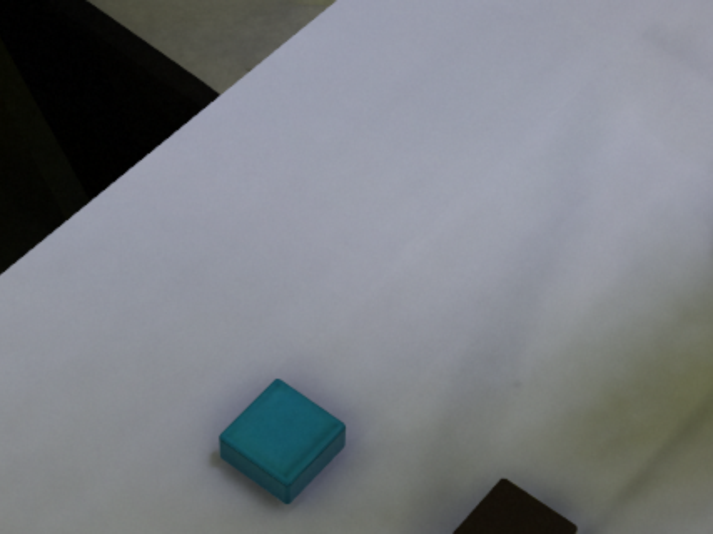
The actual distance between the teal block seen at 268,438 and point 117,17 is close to 2.1 feet.
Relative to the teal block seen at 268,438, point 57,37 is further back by 2.1 feet.
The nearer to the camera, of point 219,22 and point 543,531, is point 543,531.
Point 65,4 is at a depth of 4.6 feet.
